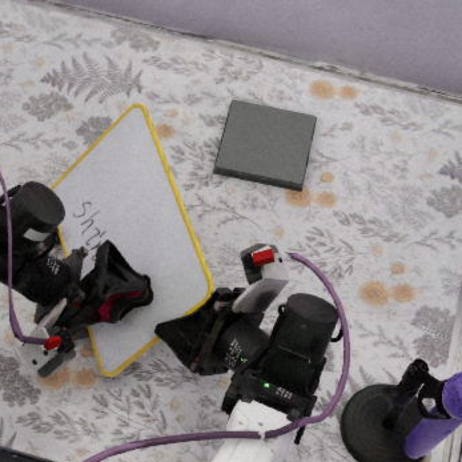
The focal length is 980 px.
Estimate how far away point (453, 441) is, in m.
1.252
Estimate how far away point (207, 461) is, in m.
1.211
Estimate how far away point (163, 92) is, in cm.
149.5
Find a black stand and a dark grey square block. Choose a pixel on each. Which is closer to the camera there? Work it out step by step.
Black stand: at (378, 430), depth ≈ 121.5 cm
Dark grey square block: at (241, 153), depth ≈ 142.2 cm
Depths: 121.5 < 142.2
Closer to the camera: black stand
